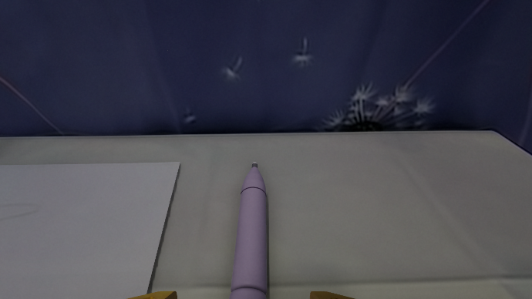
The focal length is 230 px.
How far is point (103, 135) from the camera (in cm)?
29.0
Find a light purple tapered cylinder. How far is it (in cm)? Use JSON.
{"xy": [252, 259], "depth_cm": 14.1}
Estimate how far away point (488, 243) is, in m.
0.18
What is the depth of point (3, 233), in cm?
17.5
